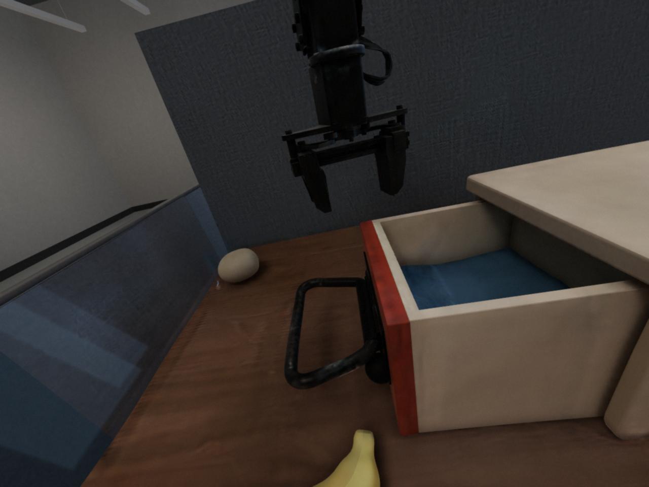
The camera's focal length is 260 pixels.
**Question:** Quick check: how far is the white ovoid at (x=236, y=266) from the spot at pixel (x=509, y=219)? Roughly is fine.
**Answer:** 0.28 metres

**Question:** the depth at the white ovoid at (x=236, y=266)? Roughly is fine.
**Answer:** 0.32 metres

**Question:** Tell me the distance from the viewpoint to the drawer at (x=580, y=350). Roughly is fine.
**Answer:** 0.11 metres

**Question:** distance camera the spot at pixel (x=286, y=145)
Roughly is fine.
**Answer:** 0.36 metres

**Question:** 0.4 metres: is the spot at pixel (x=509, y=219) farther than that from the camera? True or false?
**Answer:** false

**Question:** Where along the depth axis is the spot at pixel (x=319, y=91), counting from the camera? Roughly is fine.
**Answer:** 0.19 metres

